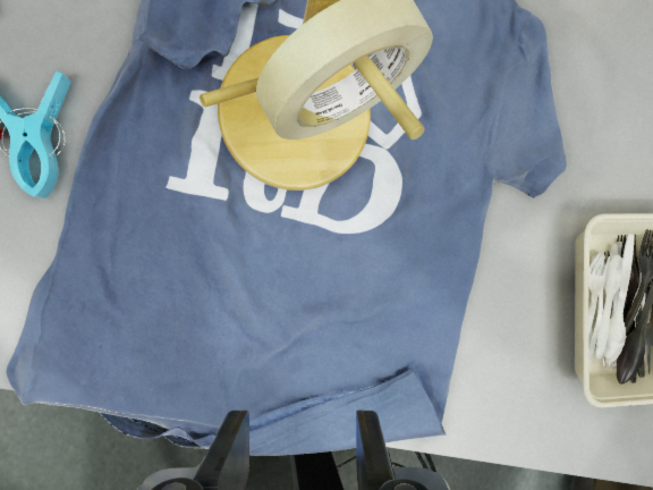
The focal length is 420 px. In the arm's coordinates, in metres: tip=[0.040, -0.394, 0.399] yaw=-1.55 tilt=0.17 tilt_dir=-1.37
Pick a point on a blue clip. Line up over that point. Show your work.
Blue clip: pixel (42, 119)
Where the gripper would land: (271, 294)
Gap right in the image: about -0.218 m
Gap up in the image: about 0.175 m
Image right, in the arm's axes = (cos(yaw), sin(yaw)) = (cos(-1.55), sin(-1.55)) = (0.021, -1.000)
Image up, in the arm's axes = (-sin(yaw), cos(yaw)) = (1.000, 0.021)
Move = gap right * image right + gap up * image up = -0.218 * (0.021, -1.000) + 0.175 * (1.000, 0.021) = (0.170, 0.222) m
Target = tip + move = (0.040, -0.394) + (0.170, 0.222) = (0.210, -0.172) m
Distance to move = sqrt(0.170^2 + 0.222^2) = 0.280 m
Lined up before moving (within 0.02 m)? 0.280 >= 0.02, so no
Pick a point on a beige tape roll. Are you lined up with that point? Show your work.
Beige tape roll: pixel (373, 22)
Where the gripper would land: (271, 294)
Gap right in the image: about 0.044 m
Gap up in the image: about 0.174 m
Image right, in the arm's axes = (cos(yaw), sin(yaw)) = (cos(-1.55), sin(-1.55)) = (0.021, -1.000)
Image up, in the arm's axes = (-sin(yaw), cos(yaw)) = (1.000, 0.021)
Move = gap right * image right + gap up * image up = 0.044 * (0.021, -1.000) + 0.174 * (1.000, 0.021) = (0.175, -0.040) m
Target = tip + move = (0.040, -0.394) + (0.175, -0.040) = (0.215, -0.434) m
Distance to move = sqrt(0.175^2 + (-0.040)^2) = 0.180 m
Lined up (within 0.02 m)? 0.180 >= 0.02, so no
